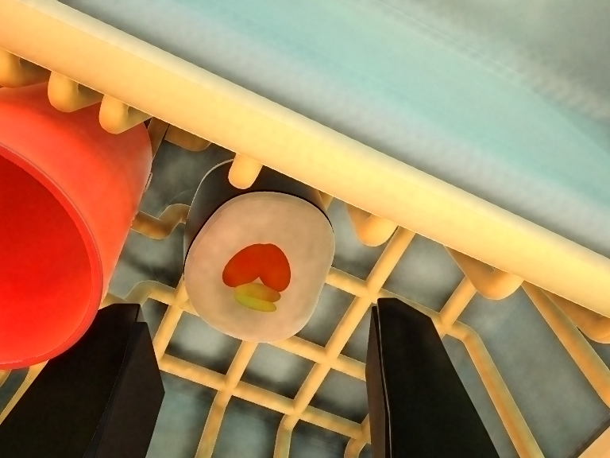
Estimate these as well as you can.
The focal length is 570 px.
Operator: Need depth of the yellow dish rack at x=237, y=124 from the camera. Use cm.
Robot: The camera is 8.6cm from the yellow dish rack at x=237, y=124.
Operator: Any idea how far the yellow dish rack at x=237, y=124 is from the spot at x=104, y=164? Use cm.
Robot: I'd say 2.6cm.
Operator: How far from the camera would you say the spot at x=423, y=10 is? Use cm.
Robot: Depth: 13.6cm.
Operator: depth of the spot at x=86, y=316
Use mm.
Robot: I'd say 89mm.
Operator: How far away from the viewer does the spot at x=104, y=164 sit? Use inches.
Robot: Approximately 3.8in.
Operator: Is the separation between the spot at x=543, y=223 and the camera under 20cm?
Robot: Yes
